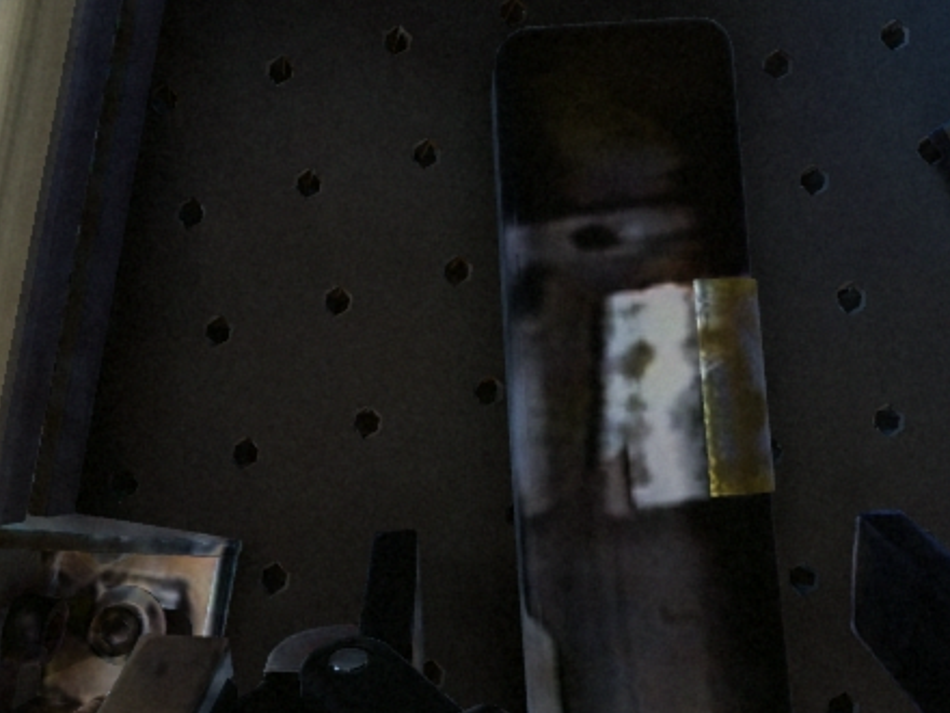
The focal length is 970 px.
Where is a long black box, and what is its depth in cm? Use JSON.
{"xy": [620, 660], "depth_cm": 16.1}
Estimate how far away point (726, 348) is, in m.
0.17
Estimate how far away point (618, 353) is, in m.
0.17
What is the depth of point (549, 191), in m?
0.17
